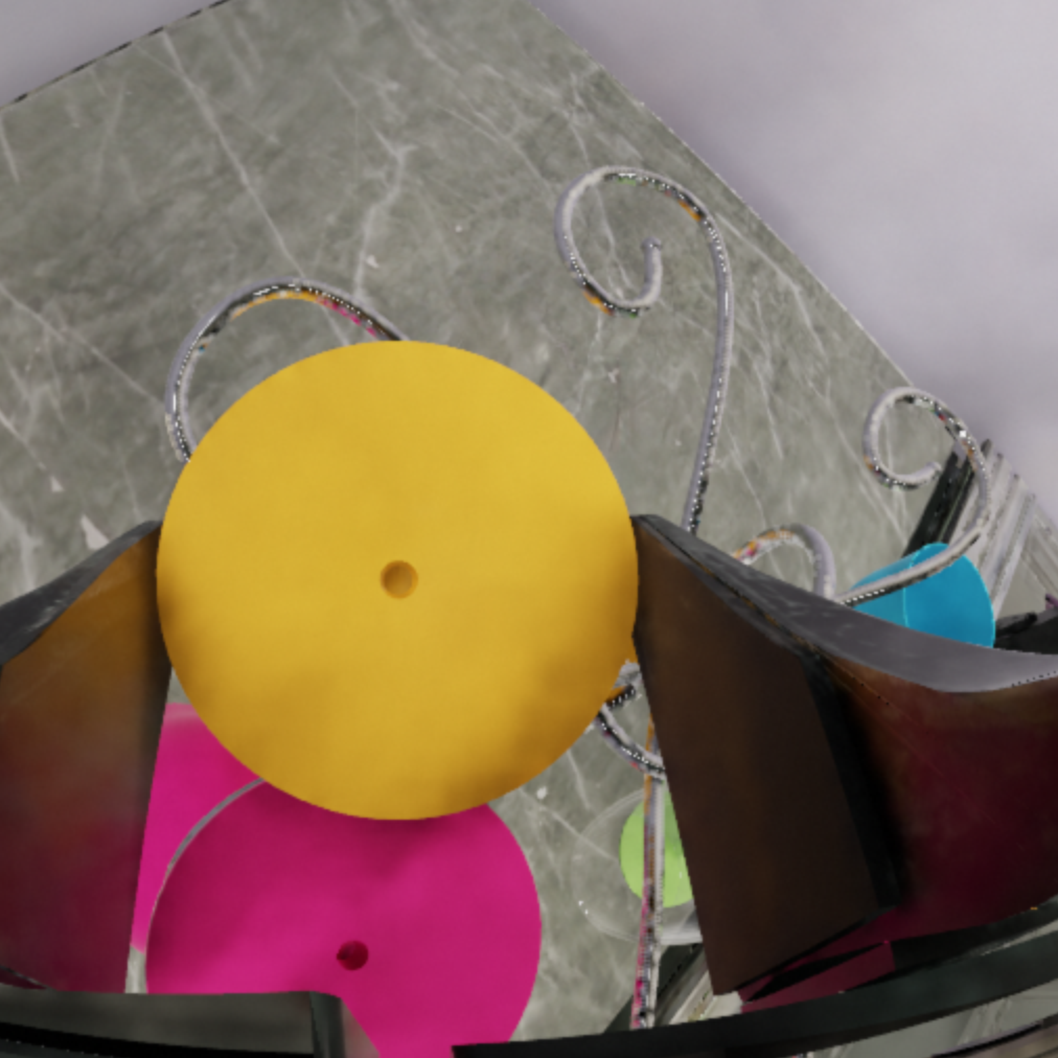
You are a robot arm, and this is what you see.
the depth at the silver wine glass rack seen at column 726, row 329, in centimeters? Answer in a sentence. The silver wine glass rack seen at column 726, row 329 appears at a camera distance of 23.7 cm.
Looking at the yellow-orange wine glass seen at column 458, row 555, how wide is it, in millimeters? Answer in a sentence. Measured across, the yellow-orange wine glass seen at column 458, row 555 comes to 75 mm.
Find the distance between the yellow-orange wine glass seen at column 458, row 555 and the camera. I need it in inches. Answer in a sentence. The camera is separated from the yellow-orange wine glass seen at column 458, row 555 by 5.6 in.
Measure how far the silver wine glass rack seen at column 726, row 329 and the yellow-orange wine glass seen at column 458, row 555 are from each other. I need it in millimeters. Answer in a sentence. The 3D distance between the silver wine glass rack seen at column 726, row 329 and the yellow-orange wine glass seen at column 458, row 555 comes to 130 mm.
